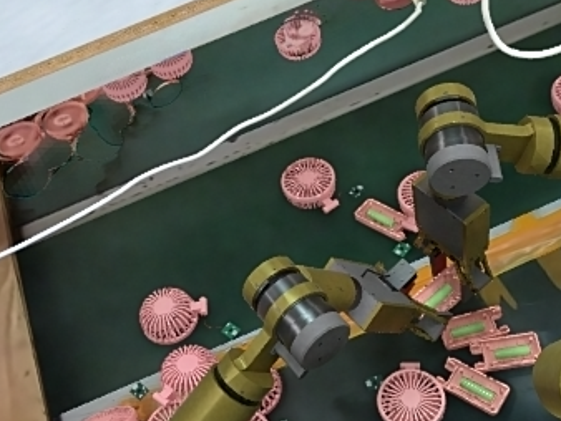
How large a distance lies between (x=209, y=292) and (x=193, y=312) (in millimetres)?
59

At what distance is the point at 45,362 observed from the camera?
132.0 centimetres

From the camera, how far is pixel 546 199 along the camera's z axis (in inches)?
52.37

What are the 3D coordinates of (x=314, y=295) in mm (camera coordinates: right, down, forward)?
(33, 84, 803)

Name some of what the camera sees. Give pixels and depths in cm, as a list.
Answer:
- white cord (487, 15): 90.6 cm

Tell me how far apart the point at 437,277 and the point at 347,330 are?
1.269 feet

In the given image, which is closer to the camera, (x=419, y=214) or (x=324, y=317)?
(x=324, y=317)

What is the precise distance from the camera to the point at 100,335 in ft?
4.367

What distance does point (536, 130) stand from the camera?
0.824 m

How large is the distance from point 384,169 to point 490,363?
1.341ft

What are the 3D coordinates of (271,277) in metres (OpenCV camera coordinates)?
(-0.009, 0.067, 0.816)

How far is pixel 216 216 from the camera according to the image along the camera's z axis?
1436 mm

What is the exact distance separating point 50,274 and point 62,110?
1.276ft

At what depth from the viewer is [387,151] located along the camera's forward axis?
145.3 centimetres

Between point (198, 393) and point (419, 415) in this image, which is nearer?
point (198, 393)

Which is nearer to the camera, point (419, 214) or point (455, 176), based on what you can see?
point (455, 176)

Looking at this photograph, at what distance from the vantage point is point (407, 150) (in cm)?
144.6

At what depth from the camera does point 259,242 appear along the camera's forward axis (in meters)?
1.384
